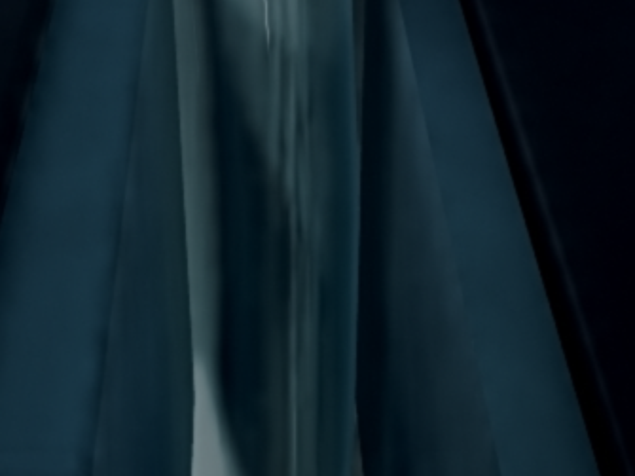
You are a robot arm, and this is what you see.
Q: Point (319, 52) — depth?
A: The depth is 5.1 cm.
Q: How far does point (522, 63) lie from the point of view of this shot?
A: I'd say 4.3 cm.
Q: What's the z-distance of point (71, 65) from the camera?
A: Approximately 4.5 cm.
Q: Looking at this photo, would you say point (88, 181) is nearer to the camera than point (374, 393)?
A: yes
Q: How far into the scene is point (306, 313), counting from the camera?
A: Around 5.4 cm.
Q: Depth to point (620, 29), please.
A: Maybe 4.5 cm.
Q: Estimate the true distance between point (620, 29) and point (374, 393).
A: Around 2.3 cm.
Q: How far are point (306, 313) and point (522, 63) from each other?
A: About 1.5 cm.
